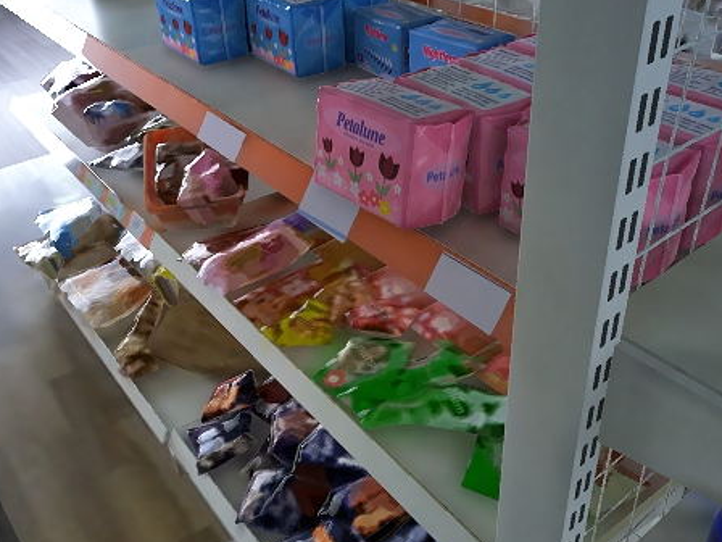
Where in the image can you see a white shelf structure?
(589, 223)

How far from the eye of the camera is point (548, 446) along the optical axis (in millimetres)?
493

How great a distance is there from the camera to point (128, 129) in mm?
1583

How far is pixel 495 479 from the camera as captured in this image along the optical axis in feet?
2.76

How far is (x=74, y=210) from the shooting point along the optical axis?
2.10m

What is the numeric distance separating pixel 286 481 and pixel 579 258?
1.08 metres

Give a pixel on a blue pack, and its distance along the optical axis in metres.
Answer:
[313, 39], 0.992 metres

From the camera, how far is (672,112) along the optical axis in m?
0.62

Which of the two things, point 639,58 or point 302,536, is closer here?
point 639,58

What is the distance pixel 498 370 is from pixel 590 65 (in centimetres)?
66.0

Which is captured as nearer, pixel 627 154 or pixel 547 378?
pixel 627 154

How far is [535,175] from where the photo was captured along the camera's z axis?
1.342ft

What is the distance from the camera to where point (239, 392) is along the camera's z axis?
1567 millimetres

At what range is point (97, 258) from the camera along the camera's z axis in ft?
6.67

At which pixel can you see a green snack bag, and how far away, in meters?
(450, 412), 0.911 meters

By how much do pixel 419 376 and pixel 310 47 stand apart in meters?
0.46

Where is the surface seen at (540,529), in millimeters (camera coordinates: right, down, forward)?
(129, 186, 539)

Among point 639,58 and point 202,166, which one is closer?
point 639,58

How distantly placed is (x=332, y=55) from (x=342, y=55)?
19 millimetres

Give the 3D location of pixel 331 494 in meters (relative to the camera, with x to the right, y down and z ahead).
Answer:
(-0.053, 0.396, 1.322)
